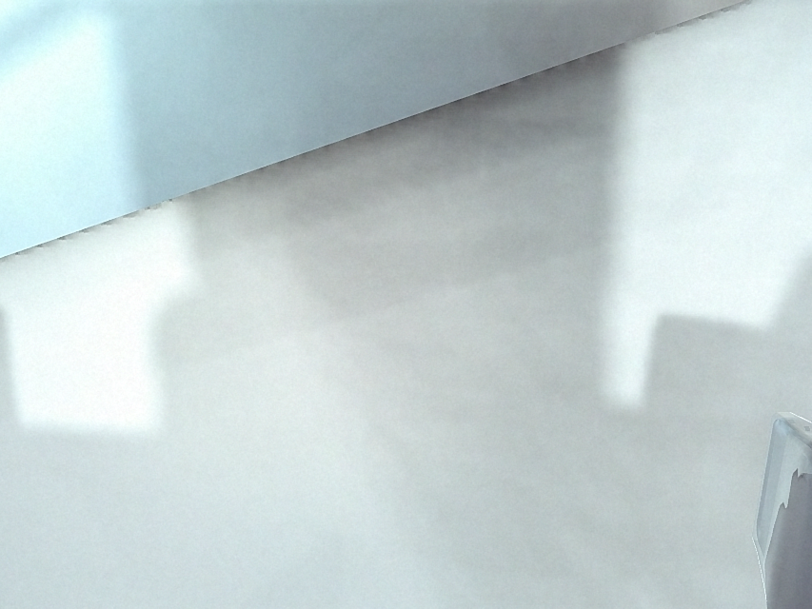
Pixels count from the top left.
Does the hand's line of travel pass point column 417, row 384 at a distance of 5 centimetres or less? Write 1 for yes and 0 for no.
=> 1
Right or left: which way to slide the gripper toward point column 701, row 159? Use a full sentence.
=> In this image, point column 701, row 159 sits on the gripper's right.
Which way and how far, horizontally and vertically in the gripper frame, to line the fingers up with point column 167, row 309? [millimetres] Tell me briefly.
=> Shift 13 millimetres to the left and 12 millimetres down.
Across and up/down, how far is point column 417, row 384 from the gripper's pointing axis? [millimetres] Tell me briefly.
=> Move 21 millimetres to the right and 21 millimetres down.
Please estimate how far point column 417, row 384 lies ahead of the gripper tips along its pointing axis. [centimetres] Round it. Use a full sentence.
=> Counting only the direction the gripper points, point column 417, row 384 is ahead of the jaw tips by 6 centimetres.
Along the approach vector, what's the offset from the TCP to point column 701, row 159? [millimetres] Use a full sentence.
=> The fingertips would draw level with point column 701, row 159 after a forward move of 52 millimetres.
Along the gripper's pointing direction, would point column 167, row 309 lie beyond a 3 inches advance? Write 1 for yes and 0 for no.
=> 0
